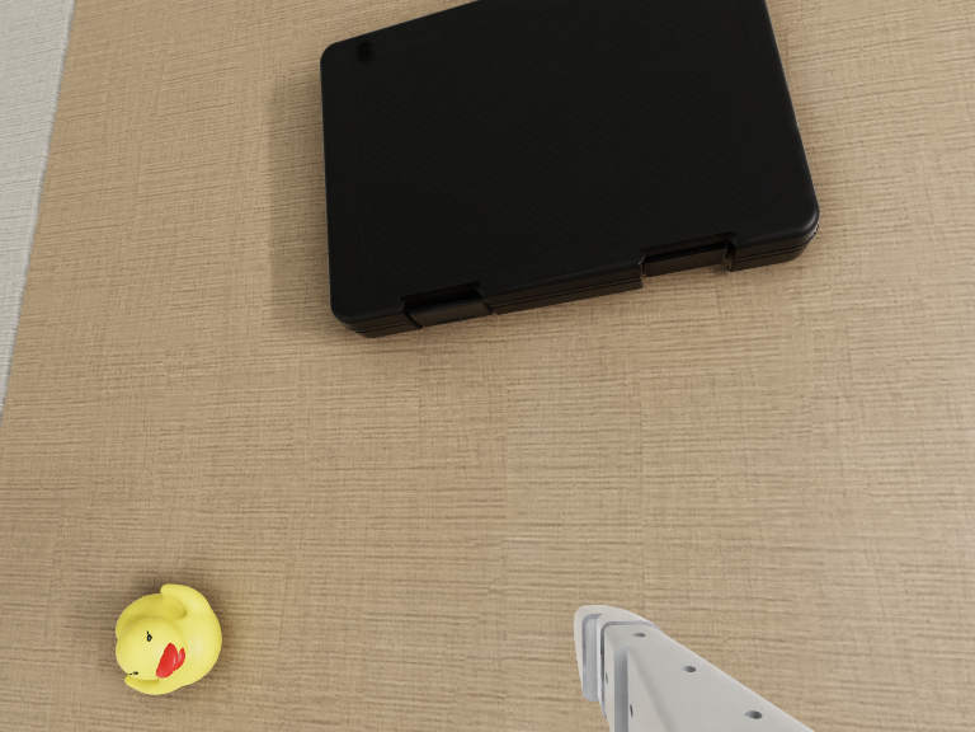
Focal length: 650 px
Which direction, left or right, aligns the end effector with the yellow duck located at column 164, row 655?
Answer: left
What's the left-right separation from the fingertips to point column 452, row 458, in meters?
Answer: left 0.011
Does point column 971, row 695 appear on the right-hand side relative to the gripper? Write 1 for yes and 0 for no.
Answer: 1
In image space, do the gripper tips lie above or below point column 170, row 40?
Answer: below
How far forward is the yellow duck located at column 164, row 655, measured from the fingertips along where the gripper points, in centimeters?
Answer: 9.2
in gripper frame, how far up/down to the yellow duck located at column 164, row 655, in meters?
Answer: down 0.055
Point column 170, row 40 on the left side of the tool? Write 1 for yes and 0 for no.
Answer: 1
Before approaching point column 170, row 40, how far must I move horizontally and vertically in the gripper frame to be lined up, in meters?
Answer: left 0.140, up 0.168
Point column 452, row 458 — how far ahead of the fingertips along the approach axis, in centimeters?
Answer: 11.3
